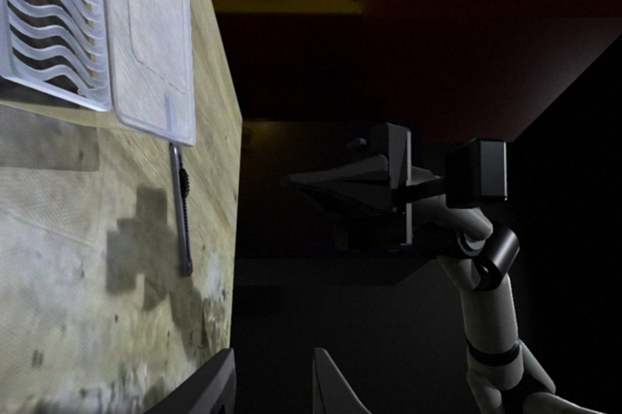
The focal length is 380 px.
In 3D, how far are the fingertips from the silver box cutter at pixel (182, 224) in mm? Tell me briefly. -> My estimate: 349 mm.
For a straight-on approach to point (498, 172), what lateral and vertical repositioning does the gripper need first in mm? Answer in a sentence. -> Slide 133 mm to the right and 17 mm up.
How far does point (505, 172) sit from the gripper fingertips in mm? Tell me briefly. -> Something like 212 mm.
Along the approach direction, how far must the gripper still advance to reach point (498, 172) in mm? Tell me briefly. -> Close to 158 mm.
